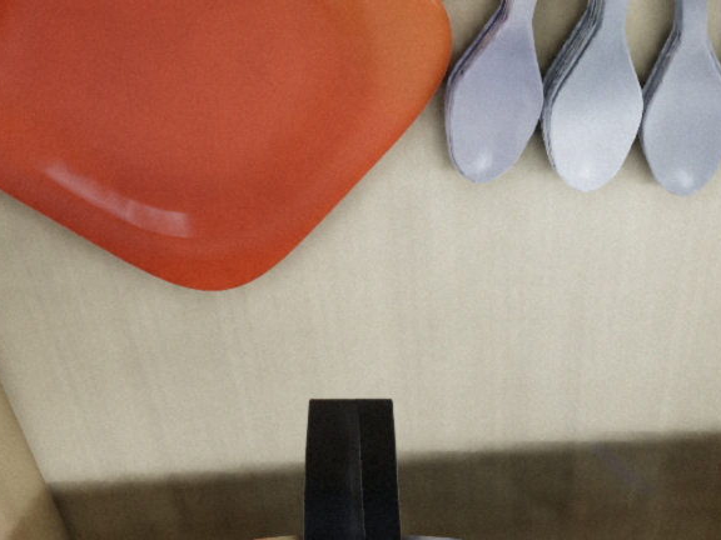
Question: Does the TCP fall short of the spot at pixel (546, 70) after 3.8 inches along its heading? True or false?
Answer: true

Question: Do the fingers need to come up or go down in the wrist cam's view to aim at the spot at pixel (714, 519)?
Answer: It has to go down to point at the spot at pixel (714, 519).

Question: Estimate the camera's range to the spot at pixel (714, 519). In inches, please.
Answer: Roughly 18.8 inches from the viewpoint.

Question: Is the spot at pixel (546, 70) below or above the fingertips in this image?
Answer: The spot at pixel (546, 70) appears above the fingertips in the image.

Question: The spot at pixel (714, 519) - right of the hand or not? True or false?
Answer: true

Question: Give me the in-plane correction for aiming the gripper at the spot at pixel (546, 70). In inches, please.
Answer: Jog 2.7 inches to the right and 0.3 inches up.

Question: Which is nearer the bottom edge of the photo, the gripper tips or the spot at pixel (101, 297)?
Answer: The gripper tips are closer to the bottom edge than the spot at pixel (101, 297).

